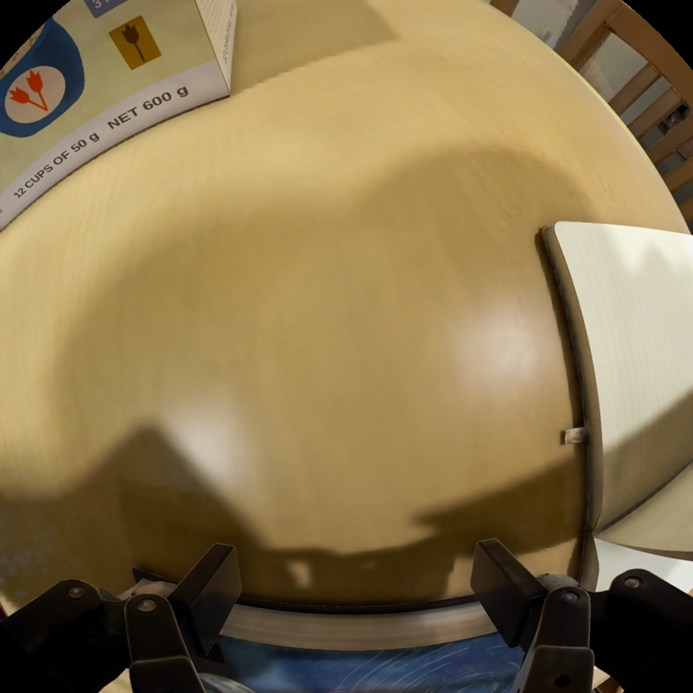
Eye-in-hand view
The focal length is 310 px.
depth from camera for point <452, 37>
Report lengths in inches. Estimated at 5.6 inches.
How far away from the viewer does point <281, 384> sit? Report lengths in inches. I'd say 4.2 inches.
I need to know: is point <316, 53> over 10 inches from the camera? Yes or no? no
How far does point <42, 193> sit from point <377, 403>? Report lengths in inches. Just about 10.9 inches.
